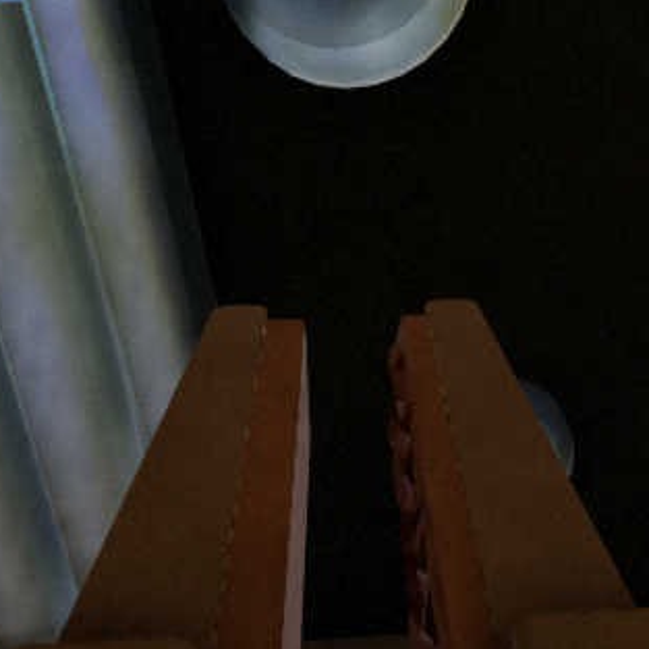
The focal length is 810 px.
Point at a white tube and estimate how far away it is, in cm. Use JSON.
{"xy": [117, 59], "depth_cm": 11.5}
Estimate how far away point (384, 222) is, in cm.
14.3
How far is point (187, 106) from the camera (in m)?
0.134
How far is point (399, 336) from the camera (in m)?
0.064
